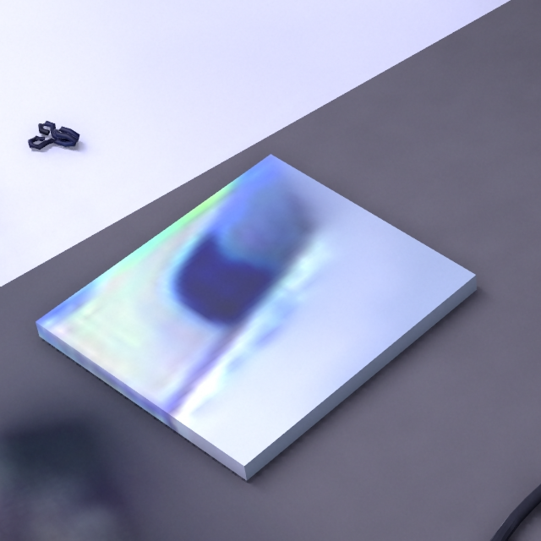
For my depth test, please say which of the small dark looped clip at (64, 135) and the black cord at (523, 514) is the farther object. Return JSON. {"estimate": "small dark looped clip"}
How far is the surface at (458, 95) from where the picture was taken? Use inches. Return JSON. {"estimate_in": 26.3}
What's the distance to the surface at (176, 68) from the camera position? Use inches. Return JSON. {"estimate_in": 26.7}
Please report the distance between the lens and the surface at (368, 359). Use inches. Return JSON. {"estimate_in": 22.5}
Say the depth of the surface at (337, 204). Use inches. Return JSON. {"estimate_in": 24.3}
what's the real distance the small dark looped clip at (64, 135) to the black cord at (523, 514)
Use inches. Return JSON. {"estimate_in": 7.7}
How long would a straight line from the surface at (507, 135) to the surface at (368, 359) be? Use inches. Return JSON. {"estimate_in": 4.5}
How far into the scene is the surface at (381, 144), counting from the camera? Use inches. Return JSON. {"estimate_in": 25.6}
